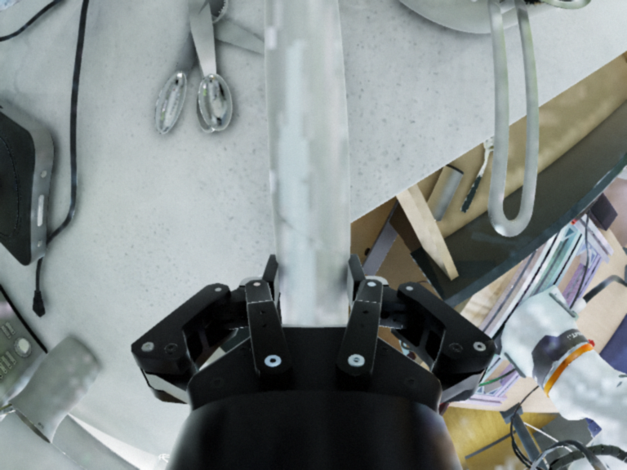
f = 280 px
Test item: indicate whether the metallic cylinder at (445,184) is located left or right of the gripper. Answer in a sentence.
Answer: Relative to the end effector, the metallic cylinder at (445,184) falls on the right.
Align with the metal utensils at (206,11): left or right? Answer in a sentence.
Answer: In this image, the metal utensils at (206,11) sits on the gripper's left.
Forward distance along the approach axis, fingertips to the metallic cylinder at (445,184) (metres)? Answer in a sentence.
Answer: Projected onto the approach axis, the distance from the fingertips to the metallic cylinder at (445,184) comes to 0.193 metres.
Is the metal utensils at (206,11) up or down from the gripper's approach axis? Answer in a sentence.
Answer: To aim directly at the metal utensils at (206,11), the end effector must shift, in its own frame, up.
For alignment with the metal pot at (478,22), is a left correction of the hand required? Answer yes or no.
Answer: no
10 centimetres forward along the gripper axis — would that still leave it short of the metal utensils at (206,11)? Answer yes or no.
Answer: no
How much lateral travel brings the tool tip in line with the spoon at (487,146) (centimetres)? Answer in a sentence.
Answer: For the fingers to line up with the spoon at (487,146), the hand should shift 26.9 centimetres to the right.
